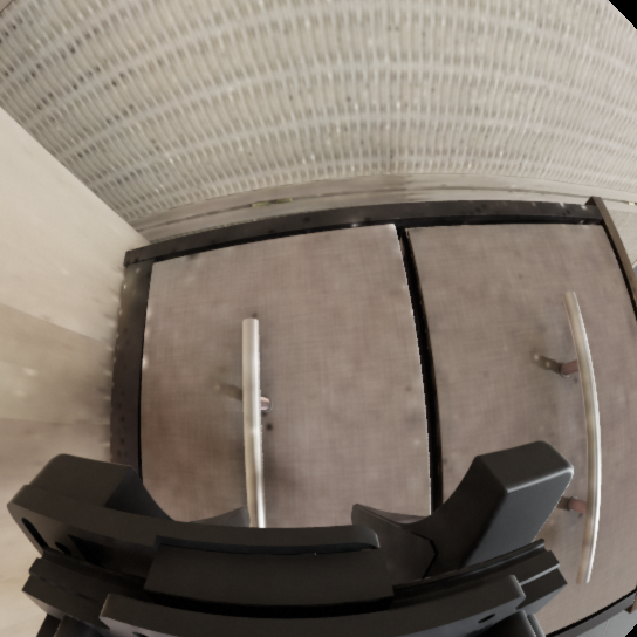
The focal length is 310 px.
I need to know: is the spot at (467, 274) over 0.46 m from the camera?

No

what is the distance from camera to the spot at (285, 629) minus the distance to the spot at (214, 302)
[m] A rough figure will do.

-0.20 m

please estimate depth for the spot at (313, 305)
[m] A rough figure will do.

0.21 m

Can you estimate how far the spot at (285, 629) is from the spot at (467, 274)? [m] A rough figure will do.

0.22 m

